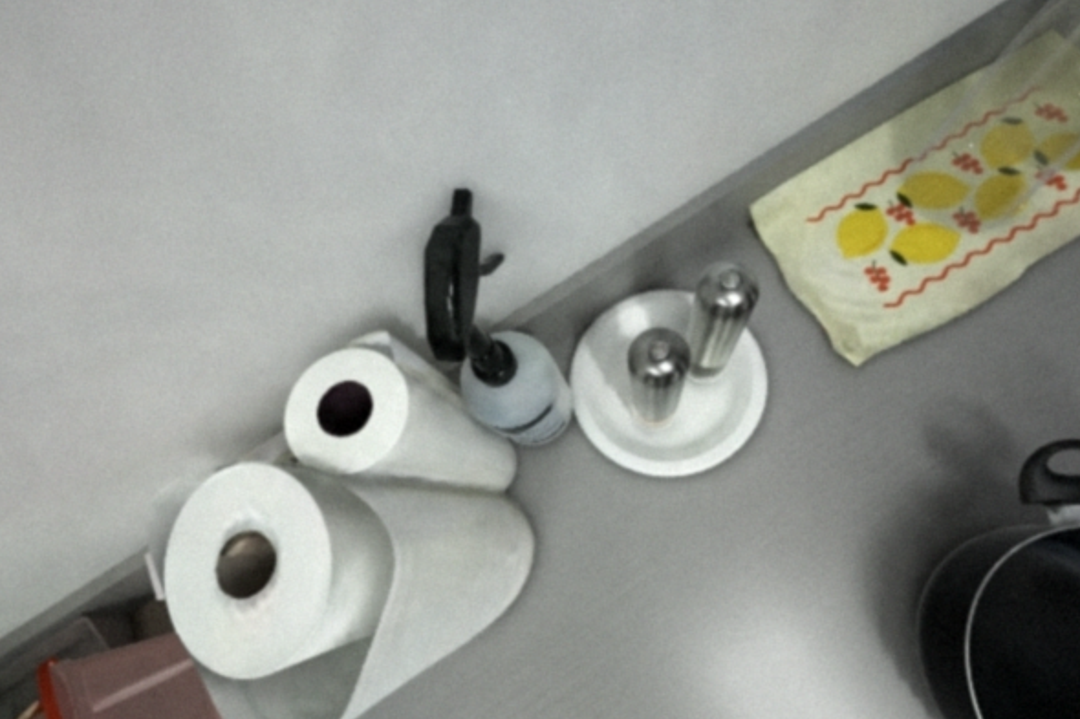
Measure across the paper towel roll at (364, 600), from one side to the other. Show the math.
Physical size ≈ 16.8 cm
Edge pixels: (290, 463), (408, 680)
Size in pixels = √((408 - 290)² + (680 - 463)²) = 247 px
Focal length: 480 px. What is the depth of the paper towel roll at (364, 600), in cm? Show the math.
Distance = focal length · physical size / size in pixels = 480 · 16.8 / 247 = 32.6 cm
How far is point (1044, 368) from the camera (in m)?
0.534
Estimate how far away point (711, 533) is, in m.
0.531
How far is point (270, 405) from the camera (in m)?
0.428
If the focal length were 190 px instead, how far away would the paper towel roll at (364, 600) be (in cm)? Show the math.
Distance = focal length · physical size / size in pixels = 190 · 16.8 / 247 = 12.9 cm
